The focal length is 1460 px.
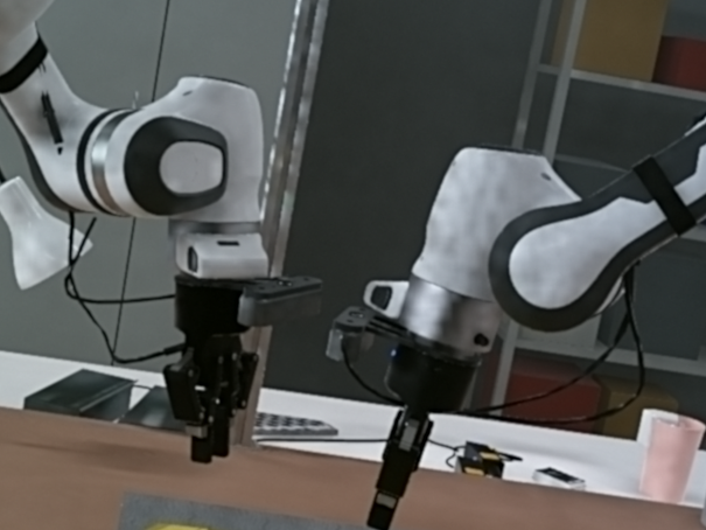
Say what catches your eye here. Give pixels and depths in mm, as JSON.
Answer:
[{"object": "pink container", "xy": [672, 444], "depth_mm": 2541}]

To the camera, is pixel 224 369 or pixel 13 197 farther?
pixel 13 197

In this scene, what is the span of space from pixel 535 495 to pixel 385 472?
3.108ft

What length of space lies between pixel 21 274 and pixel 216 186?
2.200 ft

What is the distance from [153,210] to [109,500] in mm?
649

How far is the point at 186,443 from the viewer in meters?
2.11

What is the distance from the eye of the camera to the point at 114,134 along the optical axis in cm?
127.4

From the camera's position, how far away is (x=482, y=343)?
126.4 cm

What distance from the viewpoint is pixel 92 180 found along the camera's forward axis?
129.0 centimetres

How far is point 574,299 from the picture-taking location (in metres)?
1.15

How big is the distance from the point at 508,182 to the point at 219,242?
26.9 cm

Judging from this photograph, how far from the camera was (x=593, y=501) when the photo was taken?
7.228 feet

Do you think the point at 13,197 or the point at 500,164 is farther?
the point at 13,197

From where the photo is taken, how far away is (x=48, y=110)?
1304 mm

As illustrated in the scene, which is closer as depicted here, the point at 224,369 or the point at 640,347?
the point at 640,347

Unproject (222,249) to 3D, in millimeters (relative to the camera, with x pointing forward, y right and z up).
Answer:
(1315, -118, 14)

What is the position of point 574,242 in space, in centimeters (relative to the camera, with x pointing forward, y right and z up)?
(114.6, 17.3, 1.8)

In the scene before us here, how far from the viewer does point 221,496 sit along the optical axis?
1.91 meters
